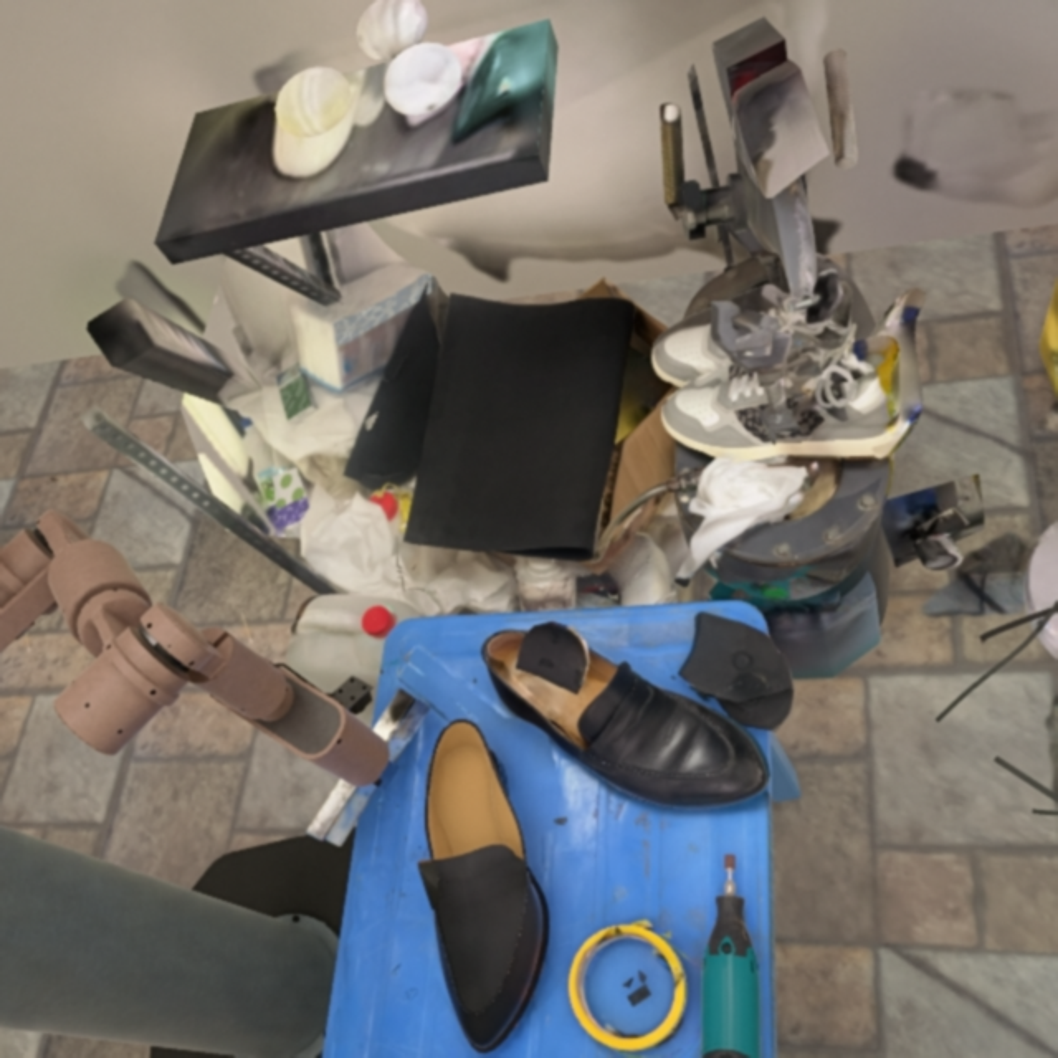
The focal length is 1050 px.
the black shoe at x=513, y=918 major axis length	27.5 cm
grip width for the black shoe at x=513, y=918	10.4 cm
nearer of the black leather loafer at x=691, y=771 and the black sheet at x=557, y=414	The black leather loafer
